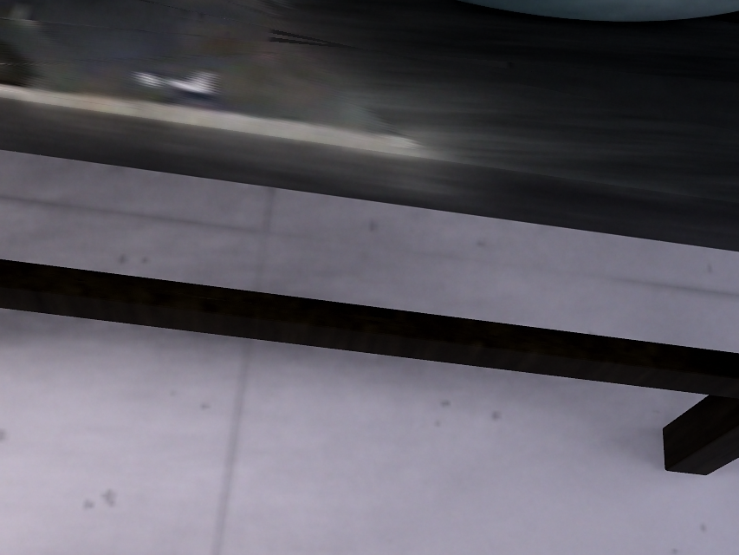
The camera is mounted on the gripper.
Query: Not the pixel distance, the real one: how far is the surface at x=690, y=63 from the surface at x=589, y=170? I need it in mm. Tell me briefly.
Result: It's about 68 mm.
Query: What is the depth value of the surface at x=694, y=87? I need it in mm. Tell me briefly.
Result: Its depth is about 346 mm.
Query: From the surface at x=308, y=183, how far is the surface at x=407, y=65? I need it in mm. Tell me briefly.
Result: Somewhere around 55 mm.
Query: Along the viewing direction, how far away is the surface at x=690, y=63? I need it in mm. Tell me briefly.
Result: Depth: 351 mm.
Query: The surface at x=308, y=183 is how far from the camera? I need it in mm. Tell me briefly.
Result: That's 338 mm.
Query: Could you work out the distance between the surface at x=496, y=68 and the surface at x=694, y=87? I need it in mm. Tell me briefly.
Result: That's roughly 76 mm.
